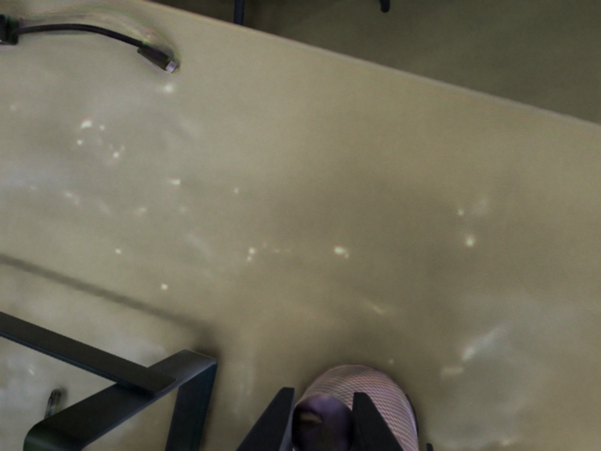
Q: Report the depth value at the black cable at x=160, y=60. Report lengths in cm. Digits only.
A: 32.8
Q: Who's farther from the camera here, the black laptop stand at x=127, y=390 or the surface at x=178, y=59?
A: surface at x=178, y=59
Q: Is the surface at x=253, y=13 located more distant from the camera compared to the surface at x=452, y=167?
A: Yes
